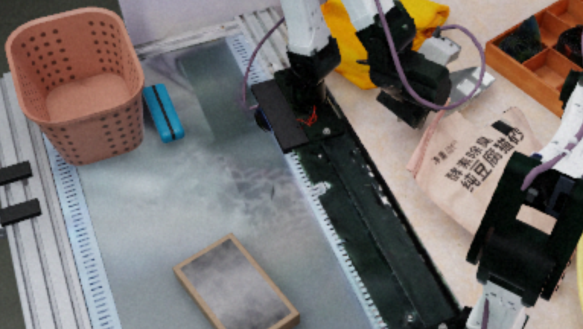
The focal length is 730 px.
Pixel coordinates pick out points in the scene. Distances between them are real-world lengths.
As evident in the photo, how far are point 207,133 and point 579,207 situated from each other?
0.837m

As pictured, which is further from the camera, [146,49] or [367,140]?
[146,49]

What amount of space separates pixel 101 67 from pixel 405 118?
2.008 ft

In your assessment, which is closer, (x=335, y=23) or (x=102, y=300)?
(x=102, y=300)

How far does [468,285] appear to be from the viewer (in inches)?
44.68

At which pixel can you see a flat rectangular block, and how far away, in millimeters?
(219,273), 1143 millimeters

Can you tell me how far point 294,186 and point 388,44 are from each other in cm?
31.5

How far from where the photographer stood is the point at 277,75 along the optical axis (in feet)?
4.733

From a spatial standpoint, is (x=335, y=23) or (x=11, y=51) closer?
(x=11, y=51)

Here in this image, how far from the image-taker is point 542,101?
1.385m

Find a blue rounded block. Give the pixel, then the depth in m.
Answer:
(159,113), 1.377 m

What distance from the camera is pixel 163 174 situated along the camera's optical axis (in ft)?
4.316

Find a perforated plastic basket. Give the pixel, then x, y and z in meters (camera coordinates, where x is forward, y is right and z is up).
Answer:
(78,72), at (1.466, -0.410, 0.177)

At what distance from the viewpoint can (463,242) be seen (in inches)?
46.81

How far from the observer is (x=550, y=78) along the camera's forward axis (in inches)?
56.34

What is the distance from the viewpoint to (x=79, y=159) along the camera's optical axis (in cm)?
131.8

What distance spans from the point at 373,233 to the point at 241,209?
0.755 ft

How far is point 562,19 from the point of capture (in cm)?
155.3

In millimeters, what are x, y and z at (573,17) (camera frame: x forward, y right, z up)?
(1556, 612, 320)

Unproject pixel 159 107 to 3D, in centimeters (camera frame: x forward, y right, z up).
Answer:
(138.8, -24.3, 10.5)
